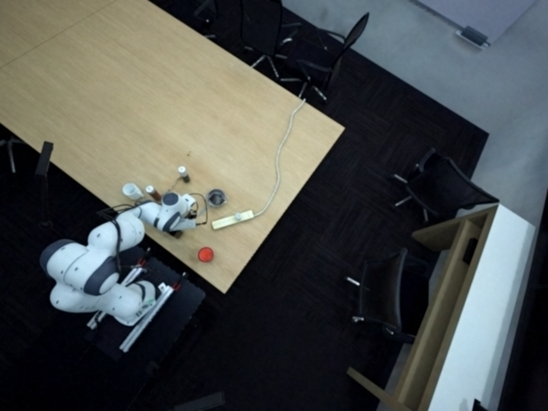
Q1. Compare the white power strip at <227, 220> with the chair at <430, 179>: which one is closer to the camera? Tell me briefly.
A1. Going with the white power strip.

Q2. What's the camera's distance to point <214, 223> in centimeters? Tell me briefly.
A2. 152 cm, roughly.

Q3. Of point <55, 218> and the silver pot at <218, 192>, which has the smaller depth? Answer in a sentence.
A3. It's the silver pot at <218, 192>.

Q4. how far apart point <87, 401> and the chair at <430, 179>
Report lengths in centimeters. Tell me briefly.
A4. Around 272 cm, point to point.

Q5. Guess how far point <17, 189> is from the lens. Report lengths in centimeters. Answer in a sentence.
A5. I'd estimate 215 cm.

